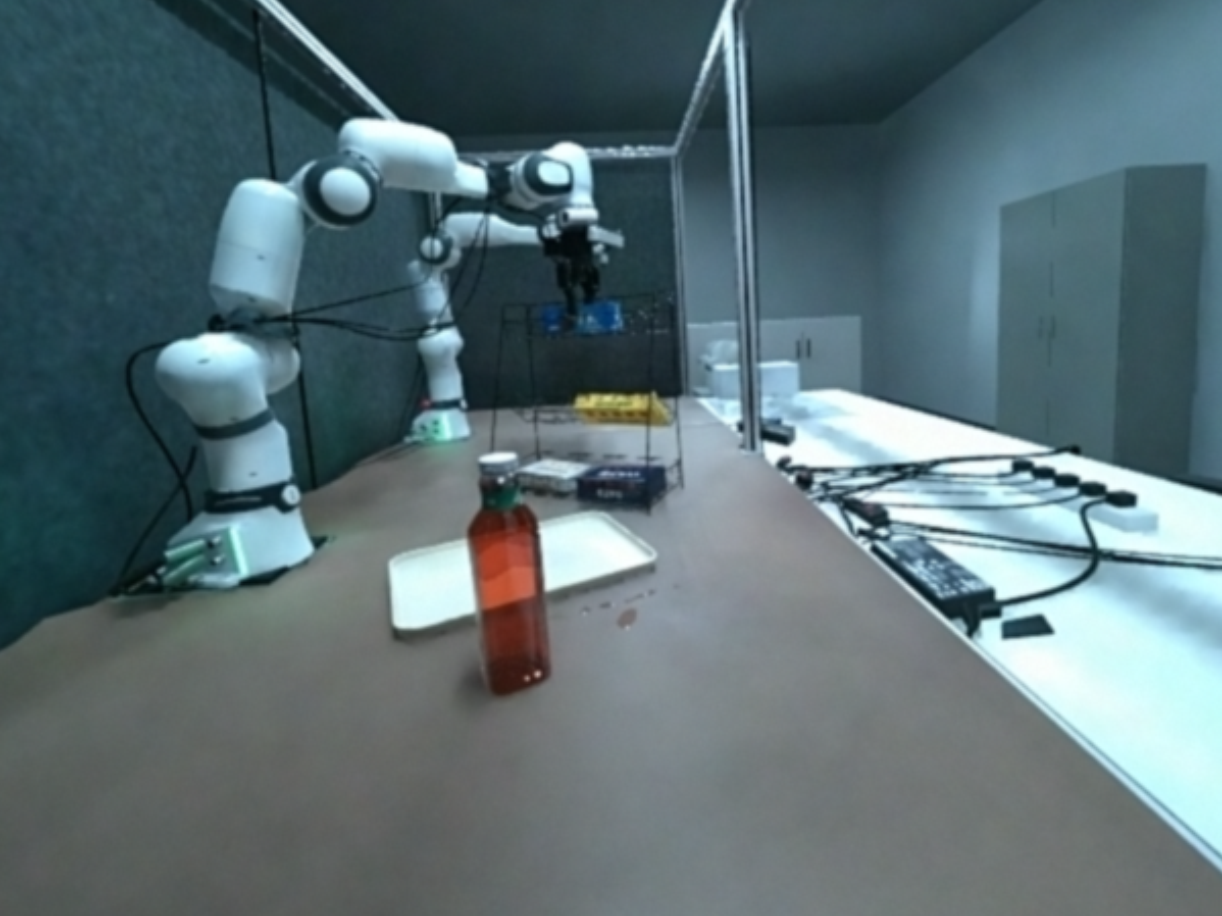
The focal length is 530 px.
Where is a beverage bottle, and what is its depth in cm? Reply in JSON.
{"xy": [515, 670], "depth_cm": 54.7}
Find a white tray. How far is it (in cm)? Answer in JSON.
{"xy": [572, 553], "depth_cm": 87.7}
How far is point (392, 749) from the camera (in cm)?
48.5
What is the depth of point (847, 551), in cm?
83.2
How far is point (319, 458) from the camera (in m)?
1.51
